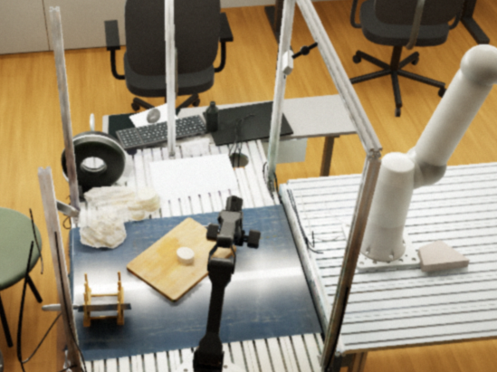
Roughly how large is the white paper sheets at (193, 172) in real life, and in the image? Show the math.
Actual size ≈ 33.0 cm
Endpoints: (152, 179), (232, 167)
Size in pixels = √((232 - 152)² + (179 - 167)²) = 81 px
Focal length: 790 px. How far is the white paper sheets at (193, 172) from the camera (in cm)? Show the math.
Distance = focal length · actual size / size in pixels = 790 · 33.0 / 81 = 321.9 cm
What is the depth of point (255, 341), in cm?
253.3
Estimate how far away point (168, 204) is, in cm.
304.9
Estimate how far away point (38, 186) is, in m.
4.233
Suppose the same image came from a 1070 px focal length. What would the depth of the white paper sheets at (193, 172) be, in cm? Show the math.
Distance = focal length · actual size / size in pixels = 1070 · 33.0 / 81 = 435.9 cm
